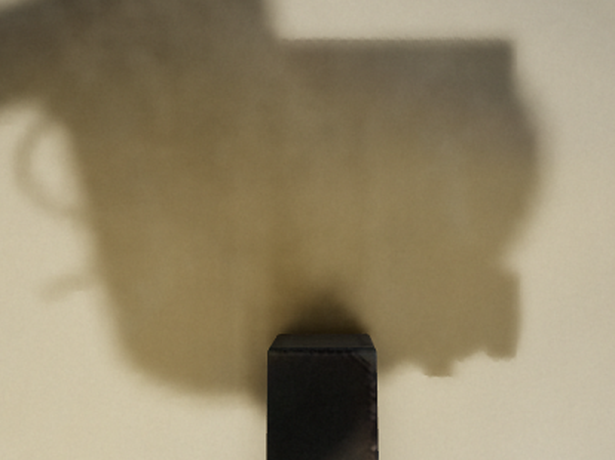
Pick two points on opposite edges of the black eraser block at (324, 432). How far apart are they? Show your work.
Physical span ≈ 4.9 cm
Edges: (265, 432), (378, 432)
Apparent span = 378 - 265 = 113 px
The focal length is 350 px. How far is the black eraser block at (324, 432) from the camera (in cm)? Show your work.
Depth = focal length · physical span / apparent span = 350 · 4.9 / 113 = 15.2 cm
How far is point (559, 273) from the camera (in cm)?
18.1
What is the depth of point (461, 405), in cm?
17.8
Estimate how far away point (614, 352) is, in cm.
17.9
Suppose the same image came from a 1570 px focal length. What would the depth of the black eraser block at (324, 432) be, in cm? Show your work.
Depth = focal length · physical span / apparent span = 1570 · 4.9 / 113 = 68.1 cm
